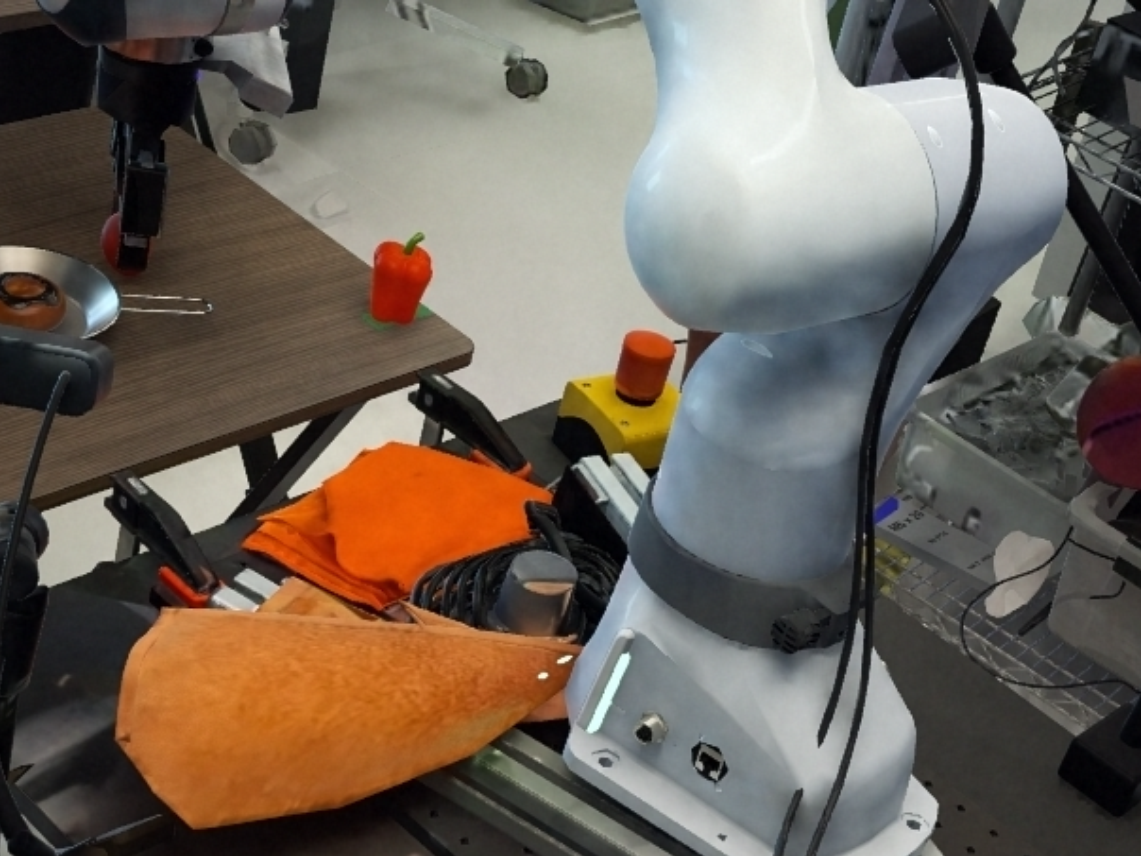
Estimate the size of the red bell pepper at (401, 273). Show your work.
Actual size ~ 6.2 cm
Opposite edges: (398, 322), (404, 246)
Size in the image = sqrt((404 - 398)**2 + (322 - 246)**2) = 76 px
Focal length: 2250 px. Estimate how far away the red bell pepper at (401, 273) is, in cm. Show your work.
Depth = focal length * actual size / size in the image = 2250 * 6.2 / 76 = 183.6 cm
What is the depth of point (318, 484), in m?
2.807
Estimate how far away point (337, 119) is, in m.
3.625
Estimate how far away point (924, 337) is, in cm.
112.1
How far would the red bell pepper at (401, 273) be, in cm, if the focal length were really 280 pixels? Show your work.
Depth = focal length * actual size / size in the image = 280 * 6.2 / 76 = 22.8 cm
